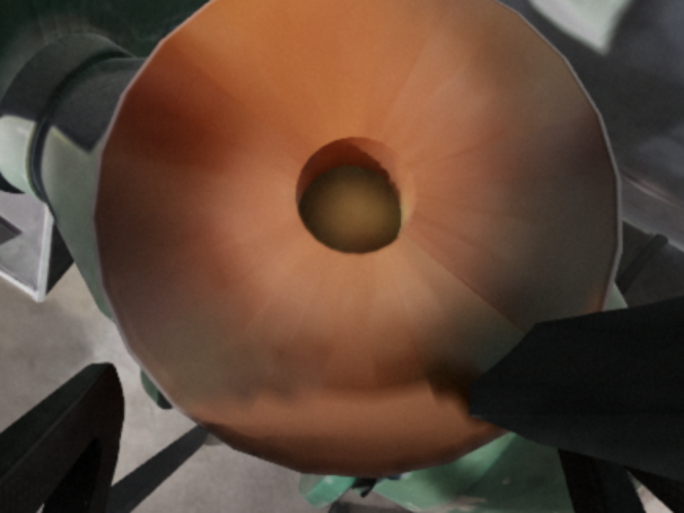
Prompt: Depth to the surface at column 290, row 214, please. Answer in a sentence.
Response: The estimated depth of the surface at column 290, row 214 from the camera is 85 mm.

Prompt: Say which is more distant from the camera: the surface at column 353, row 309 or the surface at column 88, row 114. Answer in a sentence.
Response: In terms of distance to the camera, between the surface at column 353, row 309 and the surface at column 88, row 114 the larger belongs to the surface at column 88, row 114.

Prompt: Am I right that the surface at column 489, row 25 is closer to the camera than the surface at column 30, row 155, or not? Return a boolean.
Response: true

